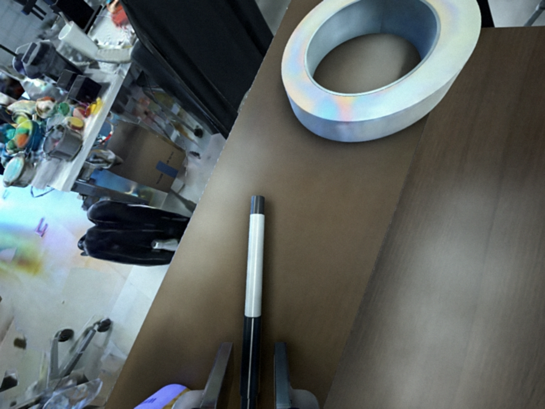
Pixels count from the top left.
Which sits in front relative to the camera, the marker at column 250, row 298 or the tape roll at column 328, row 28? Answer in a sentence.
Of the marker at column 250, row 298 and the tape roll at column 328, row 28, the shallower in depth is the marker.
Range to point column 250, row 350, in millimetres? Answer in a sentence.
The scene depth at point column 250, row 350 is 116 mm.
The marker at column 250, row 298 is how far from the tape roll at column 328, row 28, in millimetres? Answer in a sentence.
The segment joining the tape roll at column 328, row 28 and the marker at column 250, row 298 has a length of 202 mm.
